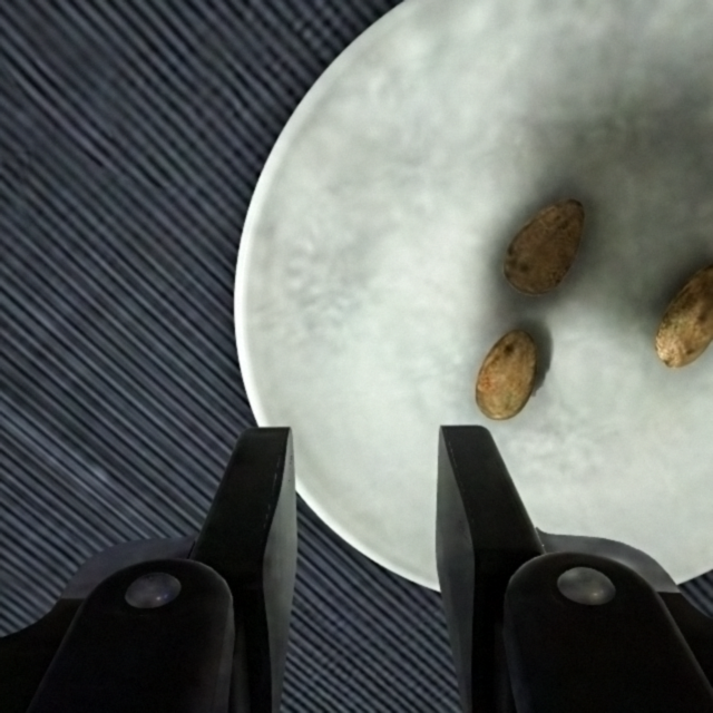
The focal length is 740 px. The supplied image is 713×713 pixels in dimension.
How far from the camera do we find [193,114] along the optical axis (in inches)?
5.86

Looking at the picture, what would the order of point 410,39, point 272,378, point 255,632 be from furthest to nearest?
point 272,378
point 410,39
point 255,632

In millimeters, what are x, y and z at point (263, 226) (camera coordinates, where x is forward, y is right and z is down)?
(142, -18, -25)

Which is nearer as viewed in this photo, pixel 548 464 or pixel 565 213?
pixel 565 213

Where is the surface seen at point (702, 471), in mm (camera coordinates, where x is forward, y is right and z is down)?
(168, 79, 26)

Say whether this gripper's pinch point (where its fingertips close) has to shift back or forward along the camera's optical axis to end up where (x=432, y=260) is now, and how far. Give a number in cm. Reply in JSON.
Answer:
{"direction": "forward", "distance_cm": 4.9}

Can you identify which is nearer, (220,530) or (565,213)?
(220,530)

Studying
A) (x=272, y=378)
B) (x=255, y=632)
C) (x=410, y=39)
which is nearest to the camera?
(x=255, y=632)

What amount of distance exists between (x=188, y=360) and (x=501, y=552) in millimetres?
112

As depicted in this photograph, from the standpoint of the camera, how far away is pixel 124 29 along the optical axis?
14.4 centimetres

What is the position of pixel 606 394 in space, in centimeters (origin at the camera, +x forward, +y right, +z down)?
(16.5, 5.6, 0.9)

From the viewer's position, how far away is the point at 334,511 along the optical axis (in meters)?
0.163

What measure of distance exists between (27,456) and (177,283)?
0.056 metres

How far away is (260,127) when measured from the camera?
150 millimetres

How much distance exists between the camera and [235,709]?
62 mm

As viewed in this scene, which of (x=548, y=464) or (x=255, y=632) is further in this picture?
(x=548, y=464)

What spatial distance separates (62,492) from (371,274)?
91 millimetres

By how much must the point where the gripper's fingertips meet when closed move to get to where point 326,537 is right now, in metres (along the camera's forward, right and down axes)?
(0.076, -0.008, 0.026)

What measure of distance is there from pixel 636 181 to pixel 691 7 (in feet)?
0.106

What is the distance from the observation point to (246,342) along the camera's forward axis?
0.490 ft

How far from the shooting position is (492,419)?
16.0 cm

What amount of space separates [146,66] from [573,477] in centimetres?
12.8

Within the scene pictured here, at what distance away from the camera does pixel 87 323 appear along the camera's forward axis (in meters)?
0.163

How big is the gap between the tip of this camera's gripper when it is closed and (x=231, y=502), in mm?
30

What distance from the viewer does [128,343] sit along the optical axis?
164 mm

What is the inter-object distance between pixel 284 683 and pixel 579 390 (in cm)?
10.9

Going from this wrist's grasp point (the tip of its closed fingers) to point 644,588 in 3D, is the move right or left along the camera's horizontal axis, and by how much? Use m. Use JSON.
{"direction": "right", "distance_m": 0.021}
